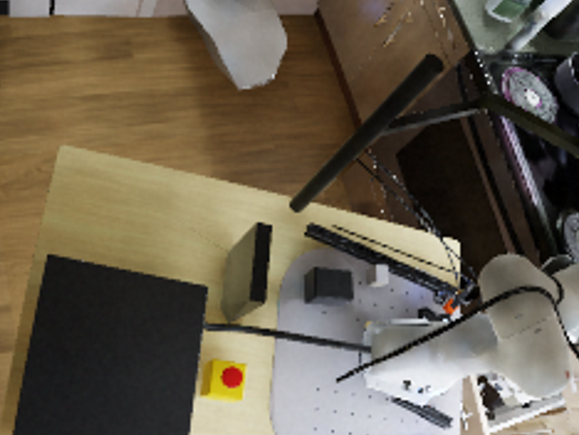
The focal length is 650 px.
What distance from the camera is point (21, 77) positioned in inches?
89.10

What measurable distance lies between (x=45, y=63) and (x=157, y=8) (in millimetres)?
517

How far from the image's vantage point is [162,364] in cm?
109.6

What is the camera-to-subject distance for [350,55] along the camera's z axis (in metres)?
2.662

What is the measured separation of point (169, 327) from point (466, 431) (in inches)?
39.83

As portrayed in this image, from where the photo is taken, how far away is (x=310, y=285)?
1.318 m

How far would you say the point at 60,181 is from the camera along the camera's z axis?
1.237 metres

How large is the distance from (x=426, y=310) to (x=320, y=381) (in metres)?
0.314

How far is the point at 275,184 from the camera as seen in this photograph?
2490 millimetres

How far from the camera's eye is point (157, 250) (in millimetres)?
1263

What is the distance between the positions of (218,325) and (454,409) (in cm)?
57.6

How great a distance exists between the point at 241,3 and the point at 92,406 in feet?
6.557

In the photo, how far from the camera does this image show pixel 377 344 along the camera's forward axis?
1289 millimetres

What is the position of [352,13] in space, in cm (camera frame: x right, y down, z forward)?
(27.2, -83.6, 259.8)

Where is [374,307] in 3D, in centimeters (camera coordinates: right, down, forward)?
(18.7, 19.3, 140.1)

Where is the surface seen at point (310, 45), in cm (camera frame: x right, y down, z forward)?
(10.4, -75.9, 283.0)

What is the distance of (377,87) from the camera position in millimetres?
2523
